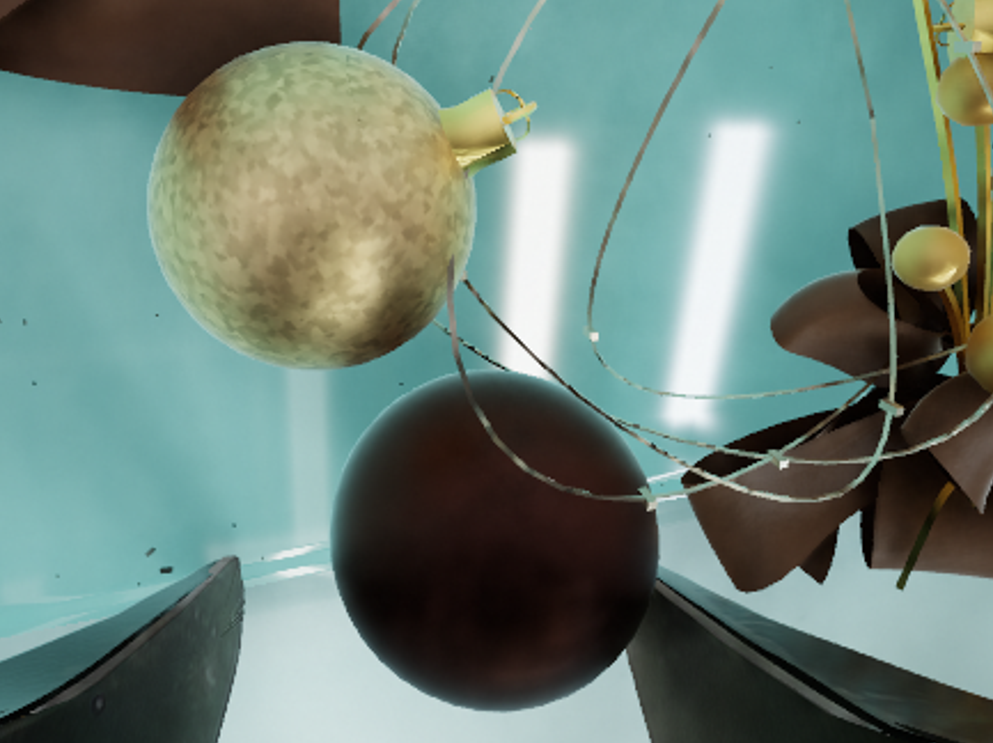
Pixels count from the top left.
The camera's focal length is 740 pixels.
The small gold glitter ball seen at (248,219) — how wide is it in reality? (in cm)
3.6

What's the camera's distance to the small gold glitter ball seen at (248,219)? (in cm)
7.1

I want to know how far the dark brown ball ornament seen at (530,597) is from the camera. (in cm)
8.8

